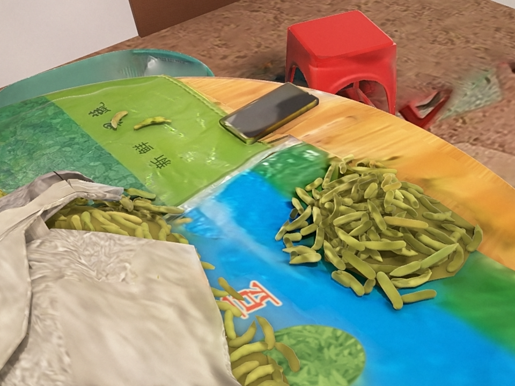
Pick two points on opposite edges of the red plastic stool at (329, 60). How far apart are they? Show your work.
Physical span ≈ 37.4 cm
Endpoints: (285, 58), (396, 63)
Span in pixels = √((396 - 285)² + (63 - 58)²) = 111 px
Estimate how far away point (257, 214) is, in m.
0.650
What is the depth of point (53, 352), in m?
0.438
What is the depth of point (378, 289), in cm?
56.1
